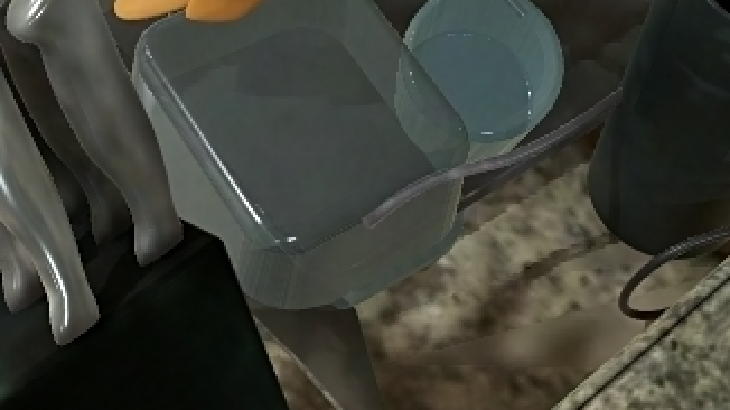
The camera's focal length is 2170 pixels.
(1) Seen from the camera, which is farther off, the spot at pixel (661, 408) or the spot at pixel (151, 140)?
Solution: the spot at pixel (661, 408)
(2) Say the depth of the spot at pixel (70, 164).
Solution: ~826 millimetres
(3) If you measured straight from the spot at pixel (70, 164) to the spot at pixel (659, 196) with a ruler, what would you get?
Solution: ~335 millimetres
(4) For this image, determine the depth of the spot at pixel (245, 310).
Solution: ~844 millimetres
(5) If I'm looking through this camera, how far away is the spot at pixel (659, 196)?
Solution: ~1044 millimetres
(6) How far away from the viewer does the spot at pixel (113, 196) sit?
Solution: ~839 millimetres
(7) what depth is the spot at pixel (240, 368) at
Solution: ~851 millimetres
(8) Distance, the spot at pixel (240, 368) to the spot at pixel (661, 408)?
Solution: ~197 millimetres
